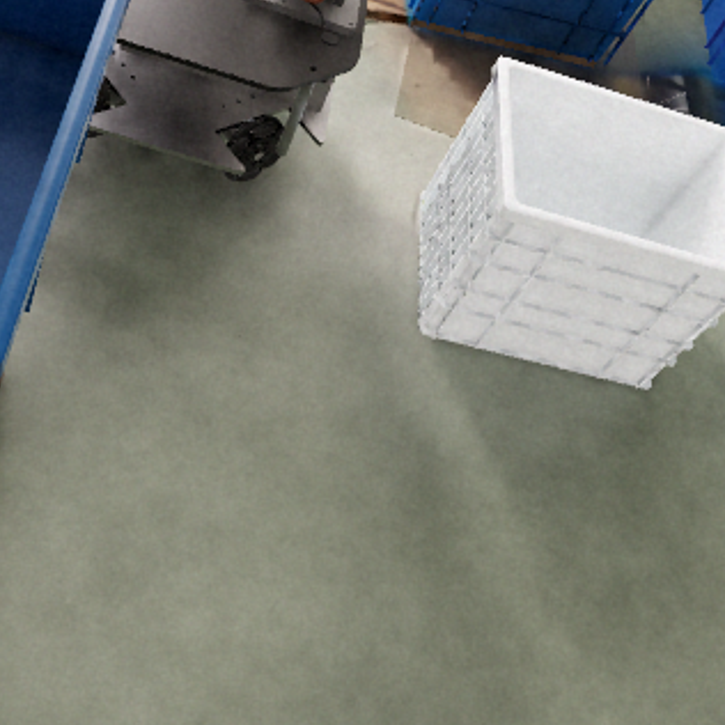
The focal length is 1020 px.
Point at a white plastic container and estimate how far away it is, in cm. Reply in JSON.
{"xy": [528, 230], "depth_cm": 155.7}
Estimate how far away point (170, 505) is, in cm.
145.4
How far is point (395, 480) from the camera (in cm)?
159.2
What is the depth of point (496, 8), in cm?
220.3
